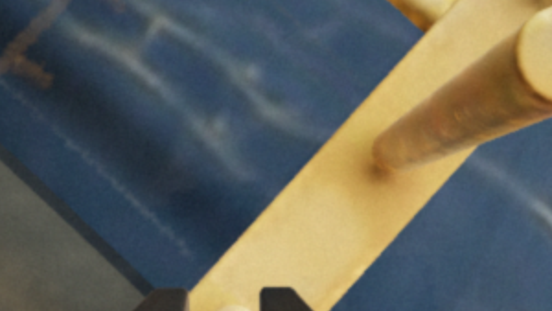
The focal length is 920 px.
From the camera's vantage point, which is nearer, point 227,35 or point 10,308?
point 10,308

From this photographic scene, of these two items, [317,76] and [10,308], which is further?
[317,76]

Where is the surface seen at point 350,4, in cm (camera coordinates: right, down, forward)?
(1.9, -3.9, 23.9)

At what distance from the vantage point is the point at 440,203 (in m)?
0.24

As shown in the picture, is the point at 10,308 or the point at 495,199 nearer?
the point at 10,308

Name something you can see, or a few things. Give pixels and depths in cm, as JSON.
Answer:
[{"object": "wooden rack", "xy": [326, 240], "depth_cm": 16.6}]

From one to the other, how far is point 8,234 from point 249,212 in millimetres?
94

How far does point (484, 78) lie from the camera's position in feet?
0.29

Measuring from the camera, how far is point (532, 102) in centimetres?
8.0

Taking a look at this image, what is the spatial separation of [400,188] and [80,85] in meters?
0.10

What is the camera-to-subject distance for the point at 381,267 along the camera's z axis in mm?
235

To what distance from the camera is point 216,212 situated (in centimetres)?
23.4

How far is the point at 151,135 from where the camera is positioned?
0.770ft

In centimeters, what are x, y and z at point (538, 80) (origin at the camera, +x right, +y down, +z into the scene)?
(2.2, -0.6, 7.8)

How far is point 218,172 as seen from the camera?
0.770ft

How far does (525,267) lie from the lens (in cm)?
23.6

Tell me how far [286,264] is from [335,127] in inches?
3.05

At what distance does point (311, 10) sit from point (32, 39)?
0.236ft
